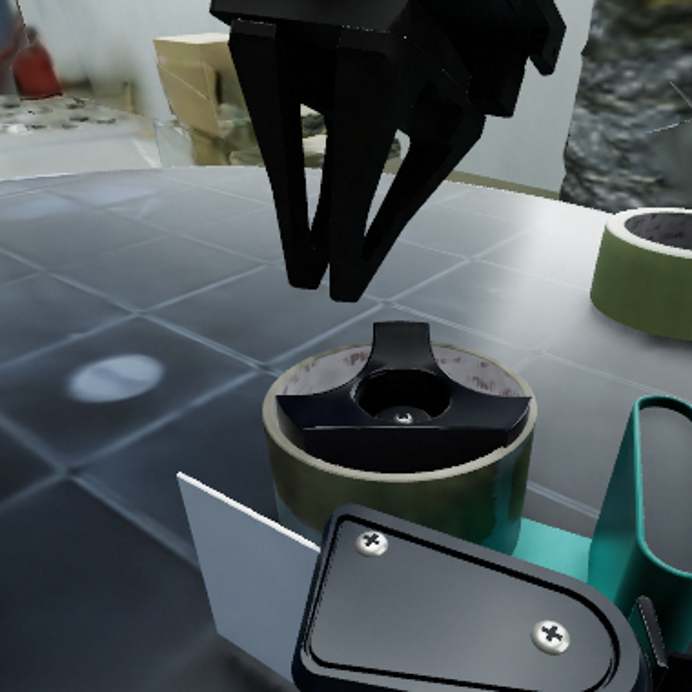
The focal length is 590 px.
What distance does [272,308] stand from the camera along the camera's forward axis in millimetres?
371

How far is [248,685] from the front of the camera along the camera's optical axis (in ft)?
0.505

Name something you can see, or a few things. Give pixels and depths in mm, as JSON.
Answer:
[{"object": "teal black tape dispenser", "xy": [412, 672], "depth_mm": 87}]

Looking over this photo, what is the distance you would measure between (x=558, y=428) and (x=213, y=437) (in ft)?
0.493

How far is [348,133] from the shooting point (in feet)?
0.598

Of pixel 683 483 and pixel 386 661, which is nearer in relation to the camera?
pixel 386 661

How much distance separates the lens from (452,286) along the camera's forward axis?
0.397 meters

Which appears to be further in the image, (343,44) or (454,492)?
(343,44)

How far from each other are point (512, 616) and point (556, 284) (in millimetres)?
335

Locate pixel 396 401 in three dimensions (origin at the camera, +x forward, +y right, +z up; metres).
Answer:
(0.201, 0.018, -0.020)

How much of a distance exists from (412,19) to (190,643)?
0.181 meters

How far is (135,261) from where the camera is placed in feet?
1.457

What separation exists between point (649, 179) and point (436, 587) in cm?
204.3

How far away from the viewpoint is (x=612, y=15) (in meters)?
1.777

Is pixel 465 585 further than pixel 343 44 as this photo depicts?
No

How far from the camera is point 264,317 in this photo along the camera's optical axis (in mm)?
360

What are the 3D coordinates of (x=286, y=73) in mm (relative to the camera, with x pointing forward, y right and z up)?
(193, -16, 79)

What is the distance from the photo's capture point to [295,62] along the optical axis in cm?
19.5
